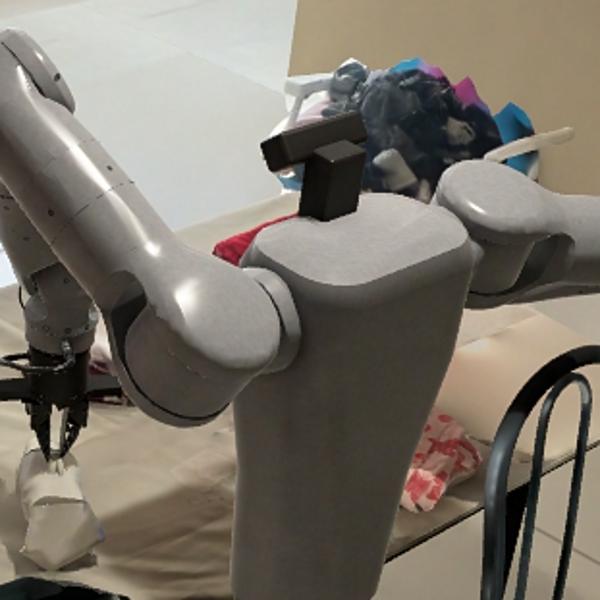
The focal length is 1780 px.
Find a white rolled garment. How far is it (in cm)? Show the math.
Pixel: (58, 521)
Endpoints: (21, 504), (90, 504)
Size in the image = 90 − 21 = 69 px
Actual size ≈ 7.8 cm
Depth = focal length × actual size ÷ size in the image = 1780 × 7.8 ÷ 69 = 201.2 cm
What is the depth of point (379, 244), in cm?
161.8
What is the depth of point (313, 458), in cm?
166.0
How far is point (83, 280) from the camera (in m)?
1.547
